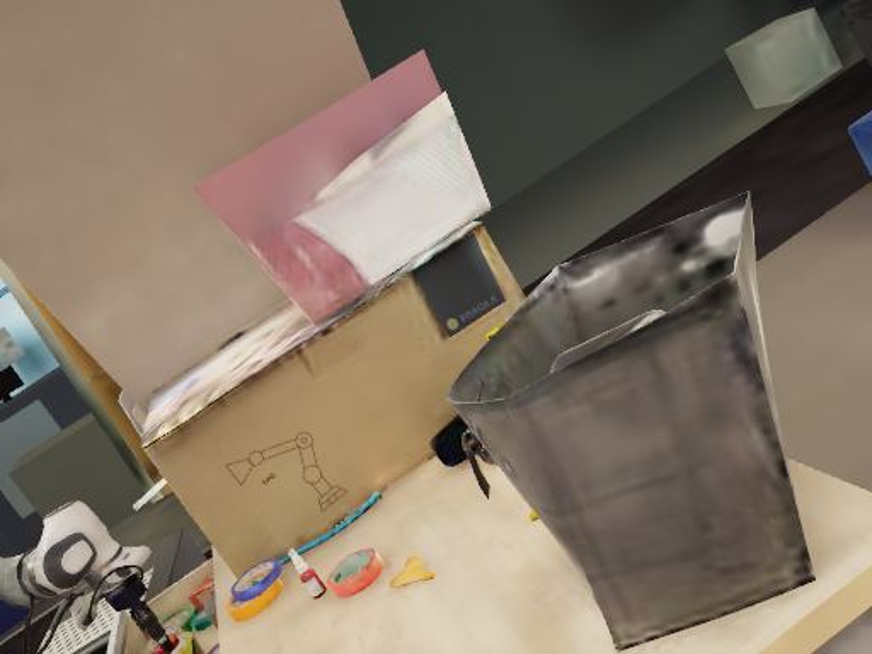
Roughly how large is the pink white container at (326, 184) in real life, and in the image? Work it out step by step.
True size ≈ 46.4 cm
Edges: (254, 256), (461, 131)
Size in the image = √((461 − 254)² + (256 − 131)²) = 242 px
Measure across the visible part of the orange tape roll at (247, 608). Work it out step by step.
True size ≈ 9.4 cm
Edges: (228, 611), (280, 592)
Size in the image = √((280 − 228)² + (611 − 592)²) = 55 px
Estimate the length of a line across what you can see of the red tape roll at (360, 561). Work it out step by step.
True size ≈ 9.0 cm
Edges: (331, 589), (379, 557)
Size in the image = √((379 − 331)² + (589 − 557)²) = 58 px
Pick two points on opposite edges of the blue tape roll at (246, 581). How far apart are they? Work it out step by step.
True size ≈ 9.2 cm
Edges: (235, 596), (279, 563)
Size in the image = √((279 − 235)² + (596 − 563)²) = 55 px
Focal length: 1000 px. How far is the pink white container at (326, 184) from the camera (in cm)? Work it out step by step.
Depth = focal length × true size / size in the image = 1000 × 46.4 / 242 = 191.7 cm
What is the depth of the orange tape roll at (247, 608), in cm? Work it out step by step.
Depth = focal length × true size / size in the image = 1000 × 9.4 / 55 = 170.9 cm
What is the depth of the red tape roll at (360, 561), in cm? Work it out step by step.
Depth = focal length × true size / size in the image = 1000 × 9.0 / 58 = 155.2 cm
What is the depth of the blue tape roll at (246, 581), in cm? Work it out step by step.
Depth = focal length × true size / size in the image = 1000 × 9.2 / 55 = 167.3 cm
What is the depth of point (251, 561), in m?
1.85
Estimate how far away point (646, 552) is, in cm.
104.0
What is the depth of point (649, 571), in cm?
104.4
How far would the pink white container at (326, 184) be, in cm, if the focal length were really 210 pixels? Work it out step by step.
Depth = focal length × true size / size in the image = 210 × 46.4 / 242 = 40.3 cm
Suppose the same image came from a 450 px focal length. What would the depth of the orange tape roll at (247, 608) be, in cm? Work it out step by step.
Depth = focal length × true size / size in the image = 450 × 9.4 / 55 = 76.9 cm
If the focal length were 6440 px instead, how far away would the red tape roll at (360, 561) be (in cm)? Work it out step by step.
Depth = focal length × true size / size in the image = 6440 × 9.0 / 58 = 999.3 cm
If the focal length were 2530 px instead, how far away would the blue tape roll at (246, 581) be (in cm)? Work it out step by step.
Depth = focal length × true size / size in the image = 2530 × 9.2 / 55 = 423.2 cm
